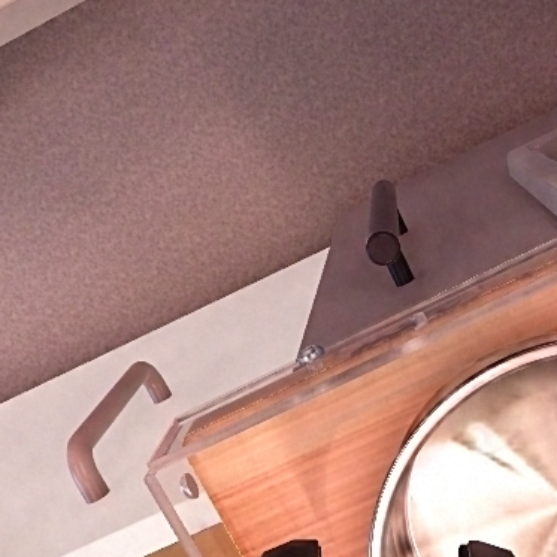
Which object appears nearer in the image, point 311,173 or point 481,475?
point 481,475

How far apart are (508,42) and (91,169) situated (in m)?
0.31

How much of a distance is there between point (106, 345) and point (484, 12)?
0.37 meters

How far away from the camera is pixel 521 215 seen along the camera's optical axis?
1.321 ft

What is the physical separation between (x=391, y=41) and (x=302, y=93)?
0.07 metres

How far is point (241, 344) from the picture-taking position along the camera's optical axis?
54.0 cm

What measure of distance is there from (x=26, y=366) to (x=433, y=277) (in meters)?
0.50

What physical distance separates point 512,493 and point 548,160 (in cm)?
22.9

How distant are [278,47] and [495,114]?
0.529 feet

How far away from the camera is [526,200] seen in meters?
0.43

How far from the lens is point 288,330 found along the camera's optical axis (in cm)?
51.3

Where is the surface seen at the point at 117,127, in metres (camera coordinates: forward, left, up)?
(0.753, 0.115, 0.108)

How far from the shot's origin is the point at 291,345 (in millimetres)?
476

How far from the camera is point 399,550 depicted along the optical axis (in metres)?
0.24

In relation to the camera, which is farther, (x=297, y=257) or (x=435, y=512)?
(x=297, y=257)

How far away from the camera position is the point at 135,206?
2.506 feet

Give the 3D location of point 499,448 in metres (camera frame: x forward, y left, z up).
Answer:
(0.236, -0.053, -0.041)

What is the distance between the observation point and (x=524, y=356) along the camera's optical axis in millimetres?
202

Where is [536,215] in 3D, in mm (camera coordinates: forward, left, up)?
(389, -101, 25)

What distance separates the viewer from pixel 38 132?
760mm
